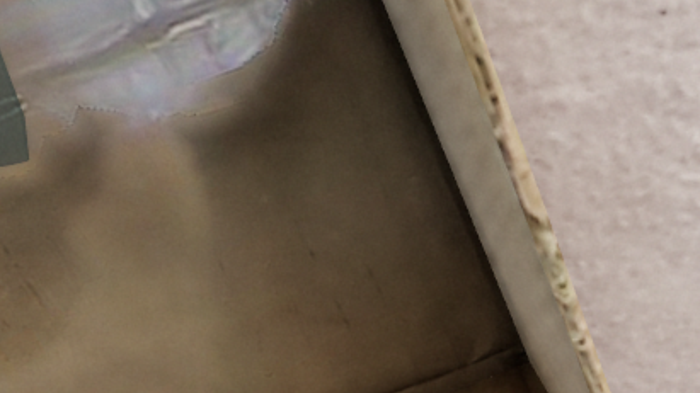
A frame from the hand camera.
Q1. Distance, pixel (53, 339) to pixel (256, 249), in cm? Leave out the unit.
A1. 4.4

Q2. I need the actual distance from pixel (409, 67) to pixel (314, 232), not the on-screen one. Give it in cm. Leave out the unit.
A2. 3.6

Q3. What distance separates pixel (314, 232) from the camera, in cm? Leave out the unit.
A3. 18.0

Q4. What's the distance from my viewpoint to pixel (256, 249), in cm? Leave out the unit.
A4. 18.1

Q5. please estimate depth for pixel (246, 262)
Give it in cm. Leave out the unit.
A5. 18.2

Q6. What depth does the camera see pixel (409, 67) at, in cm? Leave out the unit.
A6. 16.8

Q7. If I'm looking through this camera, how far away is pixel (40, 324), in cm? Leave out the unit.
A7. 18.5

